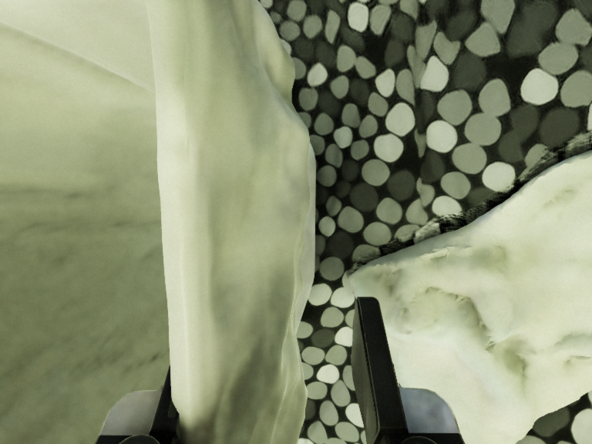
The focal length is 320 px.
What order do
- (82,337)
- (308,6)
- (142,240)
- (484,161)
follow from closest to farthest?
1. (82,337)
2. (142,240)
3. (484,161)
4. (308,6)

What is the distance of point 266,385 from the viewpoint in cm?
10.7

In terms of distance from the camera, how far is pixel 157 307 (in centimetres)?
29.7

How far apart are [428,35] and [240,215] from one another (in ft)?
1.046

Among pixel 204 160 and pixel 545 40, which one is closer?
pixel 204 160

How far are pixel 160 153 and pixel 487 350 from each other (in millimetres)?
329

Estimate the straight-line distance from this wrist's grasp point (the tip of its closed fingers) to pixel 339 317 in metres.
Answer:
0.296

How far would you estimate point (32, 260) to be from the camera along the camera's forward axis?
197 mm

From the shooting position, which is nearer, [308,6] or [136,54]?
[136,54]

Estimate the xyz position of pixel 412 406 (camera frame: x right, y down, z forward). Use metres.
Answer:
(0.029, 0.045, 0.079)

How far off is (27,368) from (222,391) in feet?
0.635

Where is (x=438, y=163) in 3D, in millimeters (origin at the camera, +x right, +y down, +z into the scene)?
(146, -60, 328)

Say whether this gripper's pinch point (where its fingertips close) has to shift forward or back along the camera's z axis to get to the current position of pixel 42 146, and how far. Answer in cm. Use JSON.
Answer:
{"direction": "forward", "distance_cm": 8.8}

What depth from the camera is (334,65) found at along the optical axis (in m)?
0.321

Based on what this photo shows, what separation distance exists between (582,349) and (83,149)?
1.457ft

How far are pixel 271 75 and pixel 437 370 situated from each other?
1.104 ft

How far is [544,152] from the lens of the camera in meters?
0.301

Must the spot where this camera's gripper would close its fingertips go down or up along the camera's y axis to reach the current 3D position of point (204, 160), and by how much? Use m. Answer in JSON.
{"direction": "up", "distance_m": 0.043}

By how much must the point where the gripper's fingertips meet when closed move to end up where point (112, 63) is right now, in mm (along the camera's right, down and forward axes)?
(-90, -110, 54)

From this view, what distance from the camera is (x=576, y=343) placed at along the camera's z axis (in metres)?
0.294

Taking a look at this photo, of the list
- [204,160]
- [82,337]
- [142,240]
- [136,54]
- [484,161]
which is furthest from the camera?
[484,161]

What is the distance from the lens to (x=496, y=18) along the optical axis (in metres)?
0.291

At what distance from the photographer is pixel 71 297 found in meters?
0.222

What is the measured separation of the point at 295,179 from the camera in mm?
138

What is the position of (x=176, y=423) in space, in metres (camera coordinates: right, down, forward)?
(-0.027, 0.046, 0.074)

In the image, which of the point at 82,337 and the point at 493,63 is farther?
the point at 493,63

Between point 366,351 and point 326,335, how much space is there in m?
0.323
